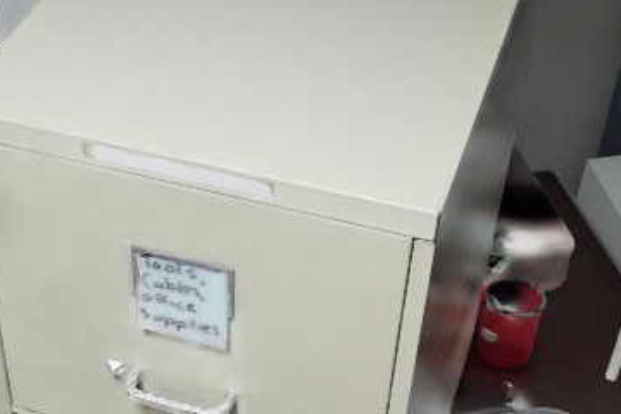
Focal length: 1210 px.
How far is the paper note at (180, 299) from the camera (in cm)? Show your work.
Actual span ≈ 7.8 cm
Edge pixels: (136, 289), (229, 311)
Span in the image = sqrt((229 - 136)^2 + (311 - 289)^2) = 96 px
Distance = focal length * actual span / span in the image = 1210 * 7.8 / 96 = 98.3 cm
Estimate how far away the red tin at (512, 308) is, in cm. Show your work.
Actual span ≈ 13.5 cm
Edge pixels: (495, 365), (522, 277)
Span in the image = sqrt((522 - 495)^2 + (365 - 277)^2) = 92 px
Distance = focal length * actual span / span in the image = 1210 * 13.5 / 92 = 177.6 cm
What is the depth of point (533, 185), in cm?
192.6
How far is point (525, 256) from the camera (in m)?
1.837
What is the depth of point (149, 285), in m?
0.963
